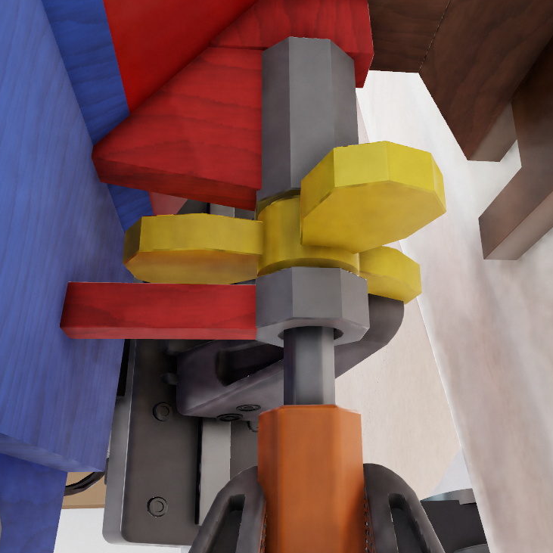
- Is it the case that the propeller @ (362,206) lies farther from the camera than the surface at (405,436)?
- Nope.
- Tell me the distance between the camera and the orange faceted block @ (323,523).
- 0.099 m.
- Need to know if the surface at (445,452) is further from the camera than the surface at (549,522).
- Yep.
